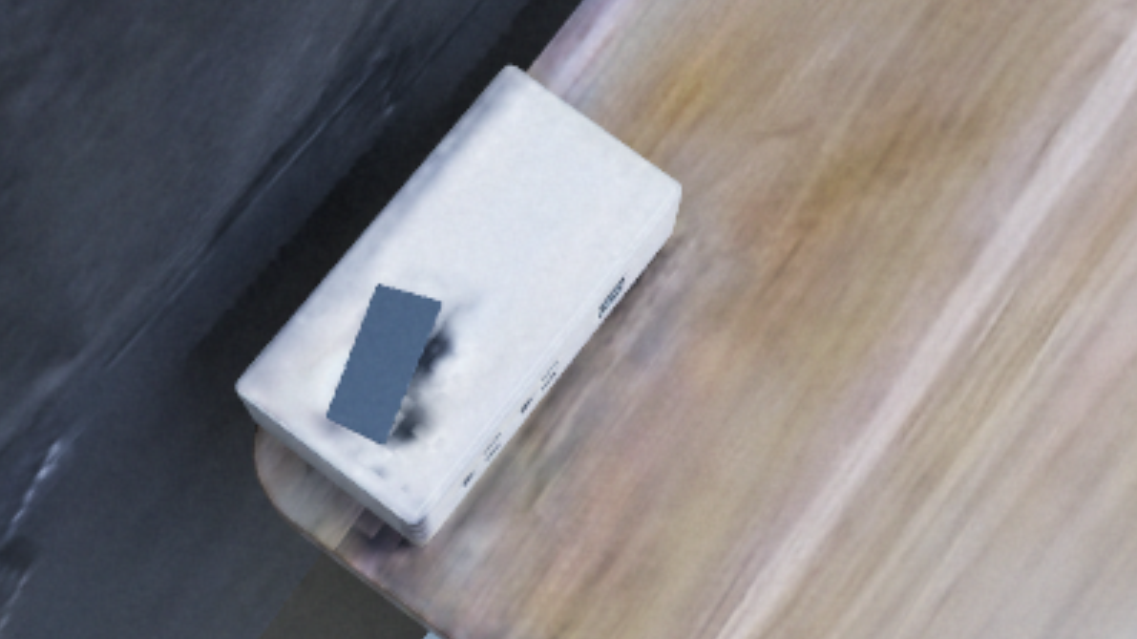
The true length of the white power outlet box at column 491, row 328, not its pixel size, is 14.0 centimetres.
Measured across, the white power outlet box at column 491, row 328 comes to 7.7 centimetres.
